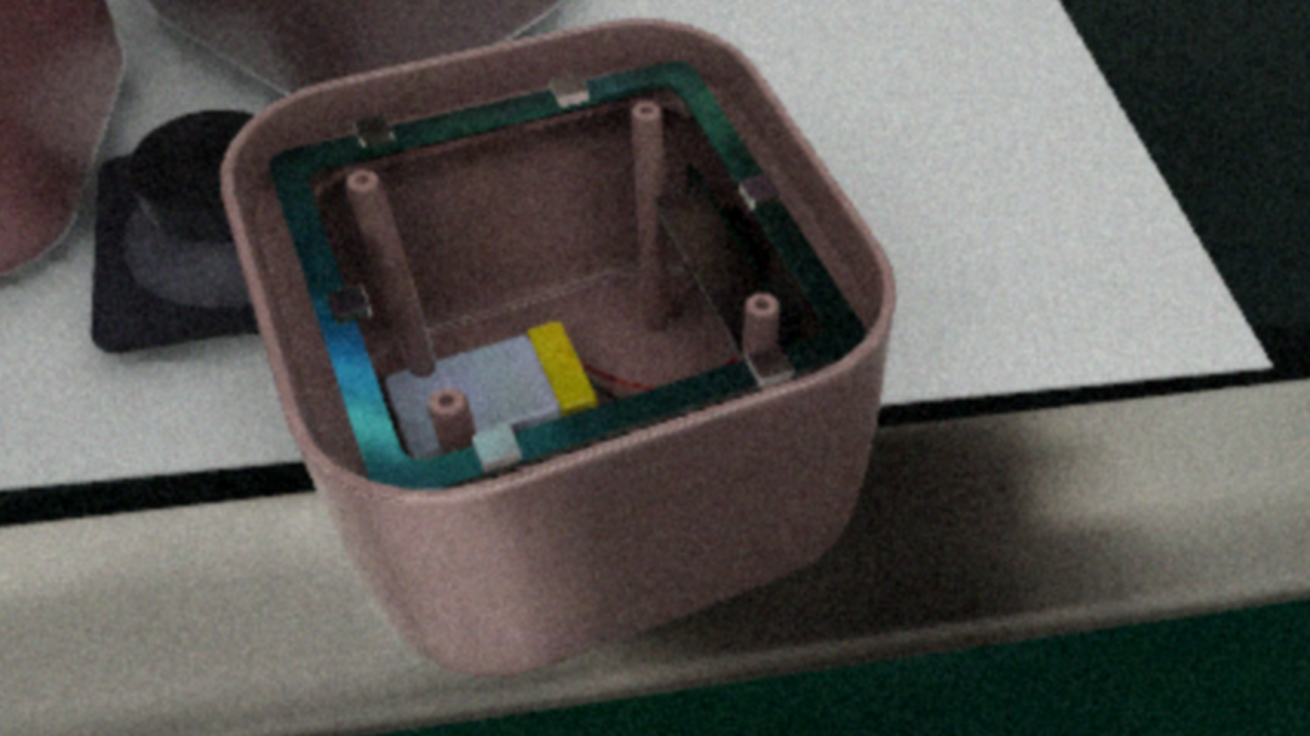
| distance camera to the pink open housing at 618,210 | 22 cm |
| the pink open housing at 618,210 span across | 8 cm |
